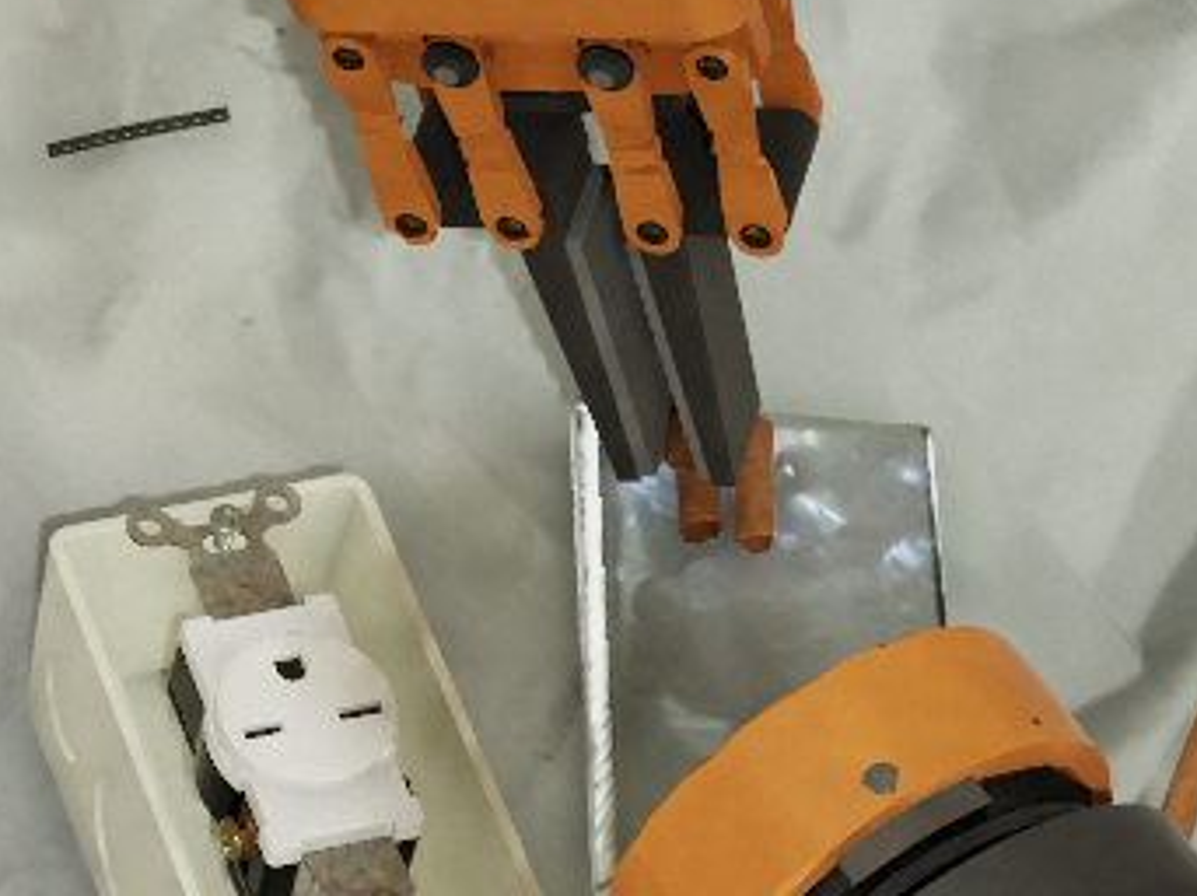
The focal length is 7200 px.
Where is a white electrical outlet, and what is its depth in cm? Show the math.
Location: (250, 719)
Edges: (182, 724), (381, 674)
Size in pixels = sqrt((381 - 182)^2 + (724 - 674)^2) = 205 px
True size: about 3.8 cm
Distance = focal length * true size / size in pixels = 7200 * 3.8 / 205 = 133.5 cm
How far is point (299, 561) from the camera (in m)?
1.304
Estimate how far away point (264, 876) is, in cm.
123.9
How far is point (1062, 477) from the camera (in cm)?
138.2
